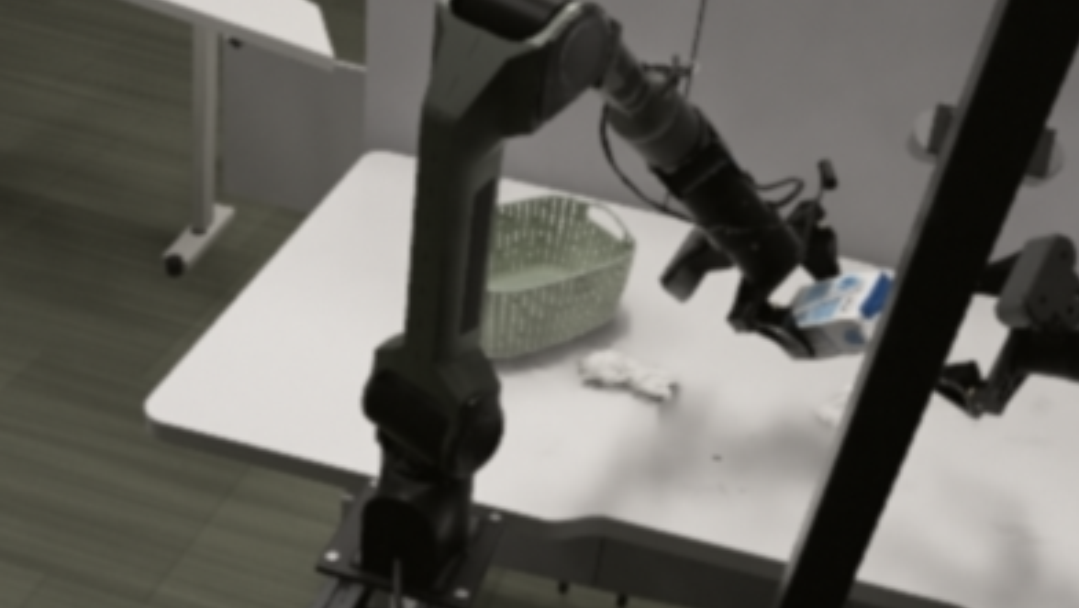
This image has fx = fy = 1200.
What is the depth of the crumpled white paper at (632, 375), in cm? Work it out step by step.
Real size ≈ 9.8 cm
Edge pixels: (578, 359), (671, 387)
Apparent size = sqrt((671 - 578)^2 + (387 - 359)^2) = 97 px
Depth = focal length * real size / apparent size = 1200 * 9.8 / 97 = 121.2 cm
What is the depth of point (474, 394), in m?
0.83
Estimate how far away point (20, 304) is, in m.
2.42
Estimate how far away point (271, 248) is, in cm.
270.7
